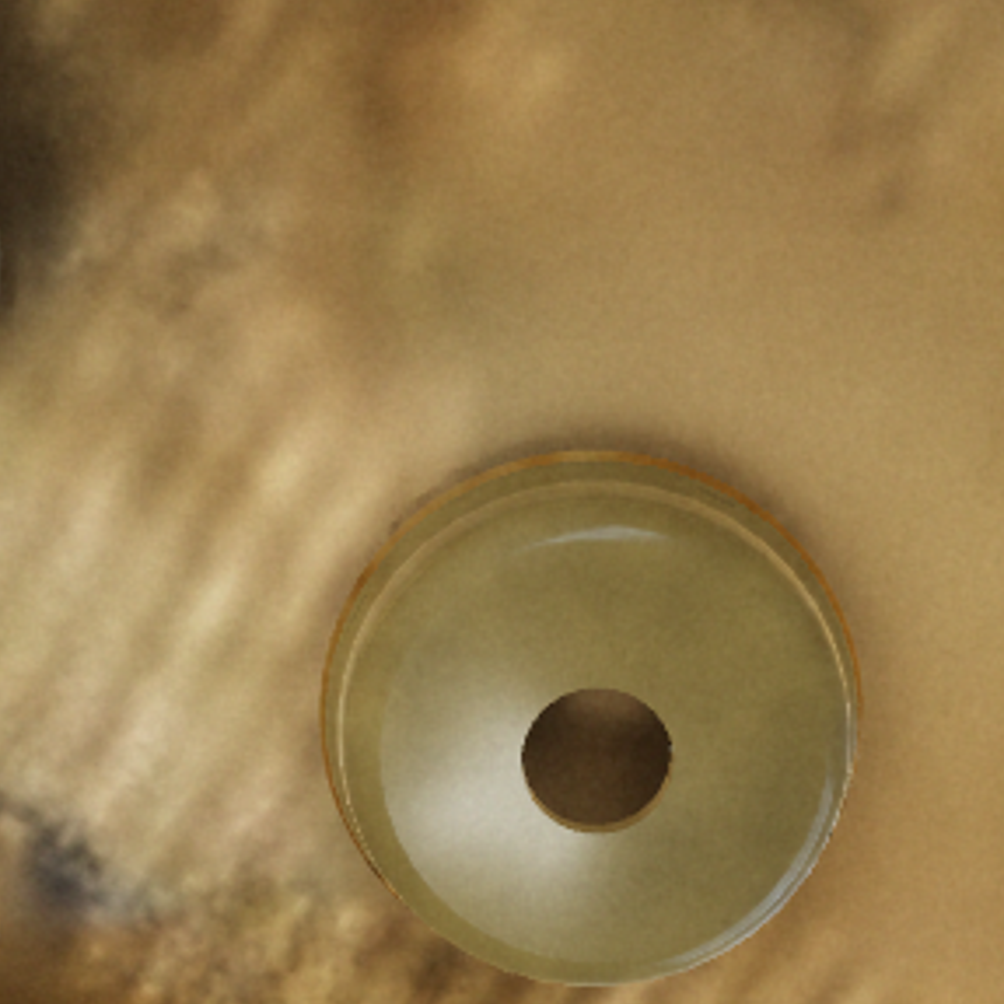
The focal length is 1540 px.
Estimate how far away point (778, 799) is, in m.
0.11
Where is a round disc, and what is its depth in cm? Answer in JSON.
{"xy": [641, 585], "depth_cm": 11.1}
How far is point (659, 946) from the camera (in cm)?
11.6
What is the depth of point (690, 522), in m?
0.11
